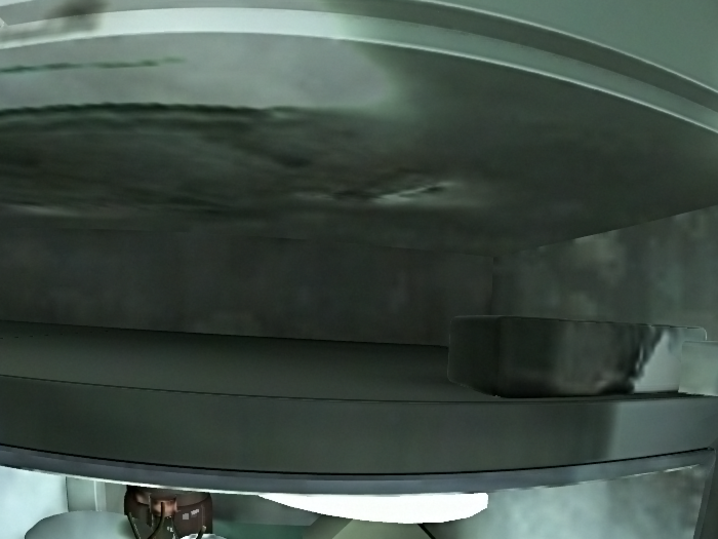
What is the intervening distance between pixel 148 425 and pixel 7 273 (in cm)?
75.2

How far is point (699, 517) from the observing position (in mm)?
187

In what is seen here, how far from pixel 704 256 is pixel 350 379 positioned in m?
0.338

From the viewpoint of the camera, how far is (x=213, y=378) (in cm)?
20.2

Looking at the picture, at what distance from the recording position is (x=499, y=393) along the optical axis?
0.608 ft

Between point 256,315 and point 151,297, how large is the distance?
173 mm

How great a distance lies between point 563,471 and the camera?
175mm

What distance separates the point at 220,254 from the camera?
736 mm

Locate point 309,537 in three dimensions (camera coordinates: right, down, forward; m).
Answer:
(-0.049, 0.276, 0.449)

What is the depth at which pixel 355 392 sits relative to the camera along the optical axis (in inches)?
7.41

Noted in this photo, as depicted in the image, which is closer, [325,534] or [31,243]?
[325,534]

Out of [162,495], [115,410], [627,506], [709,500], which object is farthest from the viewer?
[162,495]

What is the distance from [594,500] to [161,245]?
0.679m

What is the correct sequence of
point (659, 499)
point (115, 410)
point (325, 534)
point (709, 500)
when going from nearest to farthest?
point (115, 410), point (709, 500), point (659, 499), point (325, 534)

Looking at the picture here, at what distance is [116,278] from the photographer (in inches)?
28.01

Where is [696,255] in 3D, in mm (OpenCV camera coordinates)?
(301, -20, 363)

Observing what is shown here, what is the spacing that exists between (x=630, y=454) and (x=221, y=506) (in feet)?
2.139

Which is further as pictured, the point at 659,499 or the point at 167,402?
the point at 659,499

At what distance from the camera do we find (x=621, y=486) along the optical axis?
0.859 feet

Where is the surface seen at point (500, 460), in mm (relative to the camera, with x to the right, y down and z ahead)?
(56, 72, 173)

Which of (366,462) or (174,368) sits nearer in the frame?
(366,462)

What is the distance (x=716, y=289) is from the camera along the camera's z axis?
1.106 ft

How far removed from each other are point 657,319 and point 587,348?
28.5 cm
